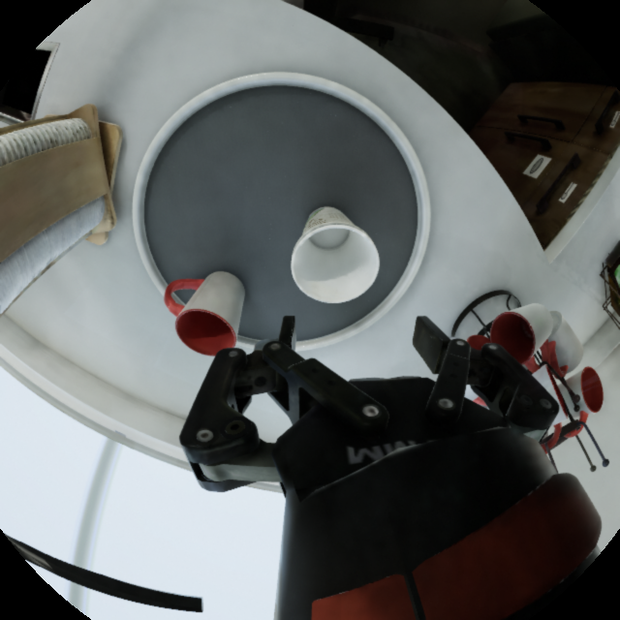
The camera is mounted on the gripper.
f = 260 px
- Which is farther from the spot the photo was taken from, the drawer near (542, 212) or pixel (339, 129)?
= drawer near (542, 212)
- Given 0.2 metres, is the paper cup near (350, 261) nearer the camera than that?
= Nope
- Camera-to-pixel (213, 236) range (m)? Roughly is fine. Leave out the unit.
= 0.36
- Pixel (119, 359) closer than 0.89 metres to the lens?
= Yep
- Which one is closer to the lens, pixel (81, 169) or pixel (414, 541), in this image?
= pixel (414, 541)
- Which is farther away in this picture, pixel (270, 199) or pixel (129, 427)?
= pixel (129, 427)
